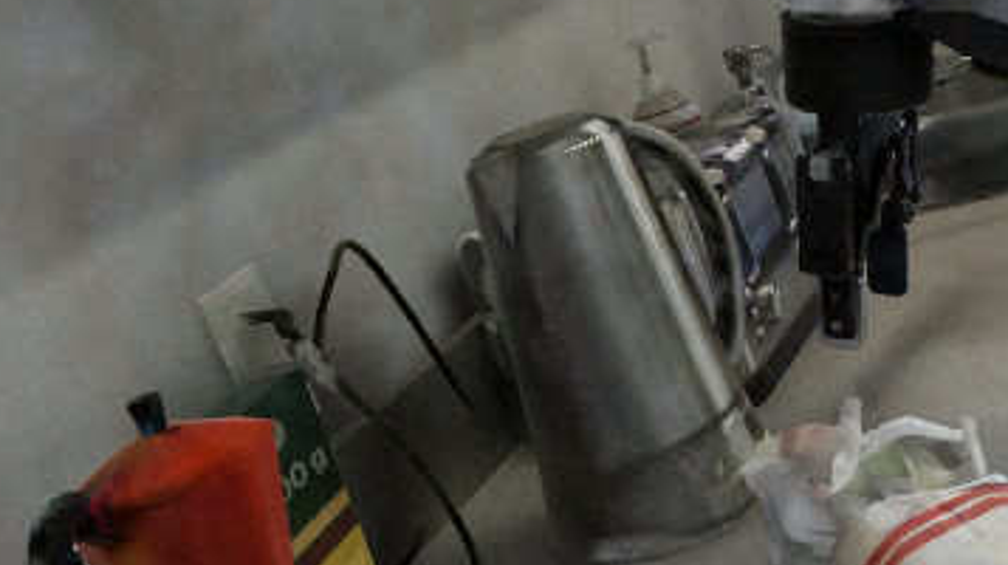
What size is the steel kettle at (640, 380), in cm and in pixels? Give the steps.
Actual span ≈ 28.3 cm
Edges: (578, 110), (679, 547)
Span in pixels = √((679 - 578)² + (547 - 110)²) = 449 px
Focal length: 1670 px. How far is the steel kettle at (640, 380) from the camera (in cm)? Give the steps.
Distance from the camera = focal length × actual span / span in pixels = 1670 × 28.3 / 449 = 105.3 cm
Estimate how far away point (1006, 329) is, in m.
1.231
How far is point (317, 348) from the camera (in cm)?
112.4
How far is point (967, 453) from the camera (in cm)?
97.5
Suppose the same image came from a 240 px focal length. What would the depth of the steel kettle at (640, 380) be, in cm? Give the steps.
Distance from the camera = focal length × actual span / span in pixels = 240 × 28.3 / 449 = 15.1 cm
